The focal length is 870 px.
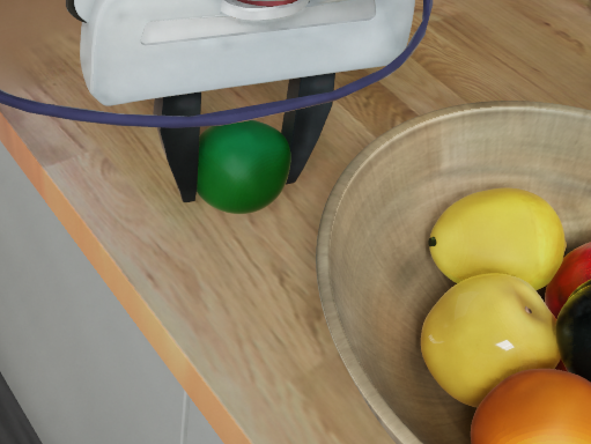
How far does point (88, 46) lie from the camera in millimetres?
474

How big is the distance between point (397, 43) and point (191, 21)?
0.14 meters

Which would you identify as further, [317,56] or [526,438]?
[317,56]

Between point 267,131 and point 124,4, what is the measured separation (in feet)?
0.52

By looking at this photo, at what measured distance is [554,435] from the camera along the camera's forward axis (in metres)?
0.42

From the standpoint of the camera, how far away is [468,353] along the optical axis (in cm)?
48.0

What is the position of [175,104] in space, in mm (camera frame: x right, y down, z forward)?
(-73, -71, 524)

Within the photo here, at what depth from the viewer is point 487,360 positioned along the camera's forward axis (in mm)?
477

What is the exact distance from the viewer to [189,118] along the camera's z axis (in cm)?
38.3

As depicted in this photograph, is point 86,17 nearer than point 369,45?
Yes

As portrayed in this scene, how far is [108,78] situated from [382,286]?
8.09 inches

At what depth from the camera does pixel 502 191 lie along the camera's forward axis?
1.791 feet

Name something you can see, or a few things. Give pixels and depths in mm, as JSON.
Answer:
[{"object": "green lime", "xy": [241, 168], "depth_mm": 565}, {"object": "yellow lemon", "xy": [463, 245], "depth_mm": 529}]

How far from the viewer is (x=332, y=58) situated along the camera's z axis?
53.1 cm

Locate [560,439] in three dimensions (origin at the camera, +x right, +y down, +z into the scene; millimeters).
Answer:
(127, 104, 421)

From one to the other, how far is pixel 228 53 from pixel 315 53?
5.6 centimetres

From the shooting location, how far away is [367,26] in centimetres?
52.3

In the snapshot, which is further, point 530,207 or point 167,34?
point 530,207
